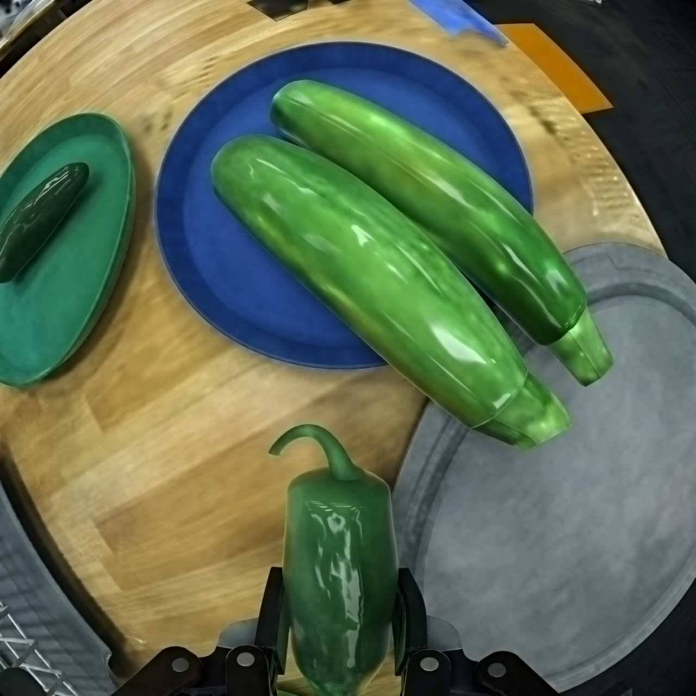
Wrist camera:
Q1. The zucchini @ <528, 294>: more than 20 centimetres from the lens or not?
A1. no

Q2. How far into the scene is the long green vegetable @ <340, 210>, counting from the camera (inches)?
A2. 4

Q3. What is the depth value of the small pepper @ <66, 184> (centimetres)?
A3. 13

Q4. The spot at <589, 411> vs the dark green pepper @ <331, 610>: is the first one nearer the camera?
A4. no

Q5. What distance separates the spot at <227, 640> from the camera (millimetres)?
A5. 71

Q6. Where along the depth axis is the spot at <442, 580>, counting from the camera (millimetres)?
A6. 147

